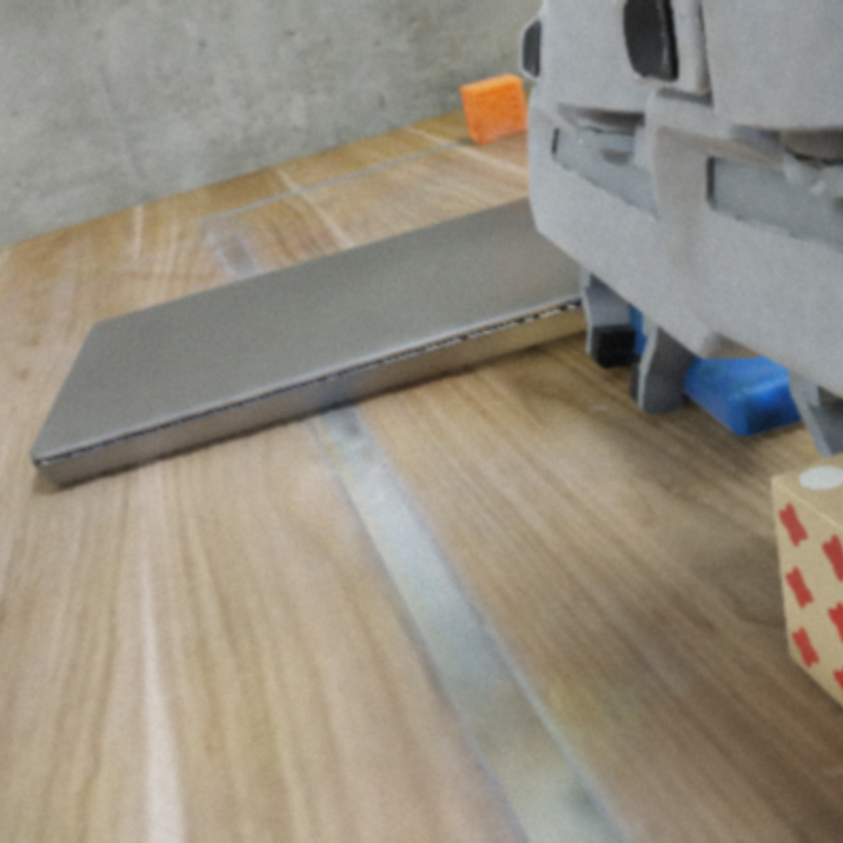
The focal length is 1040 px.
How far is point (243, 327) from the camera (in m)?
0.612
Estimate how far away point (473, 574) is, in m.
0.359
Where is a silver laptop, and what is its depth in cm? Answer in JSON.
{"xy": [452, 302], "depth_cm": 55.6}
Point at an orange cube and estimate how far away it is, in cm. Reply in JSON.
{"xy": [489, 112], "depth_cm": 106.2}
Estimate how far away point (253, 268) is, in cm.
83.5
